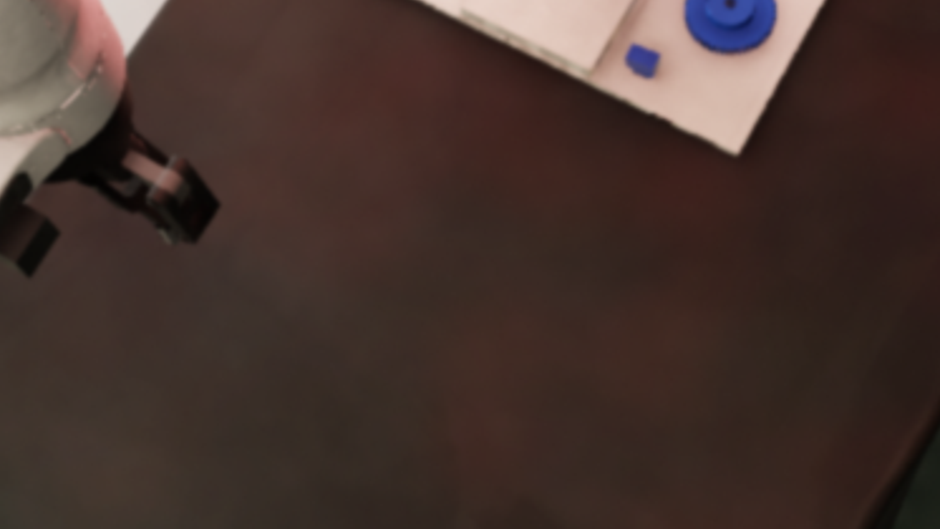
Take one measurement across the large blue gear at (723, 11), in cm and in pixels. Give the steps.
Real size ≈ 6.0 cm
Endpoints: (686, 11), (776, 11)
Size in the image = 776 − 686 = 90 px
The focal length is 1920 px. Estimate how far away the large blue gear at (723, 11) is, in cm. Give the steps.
Depth = focal length × real size ÷ size in the image = 1920 × 6.0 ÷ 90 = 128.0 cm
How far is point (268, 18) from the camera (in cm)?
139.3
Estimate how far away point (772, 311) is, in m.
1.247
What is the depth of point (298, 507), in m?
1.243
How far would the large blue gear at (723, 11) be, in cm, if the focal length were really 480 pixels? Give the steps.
Depth = focal length × real size ÷ size in the image = 480 × 6.0 ÷ 90 = 32.0 cm
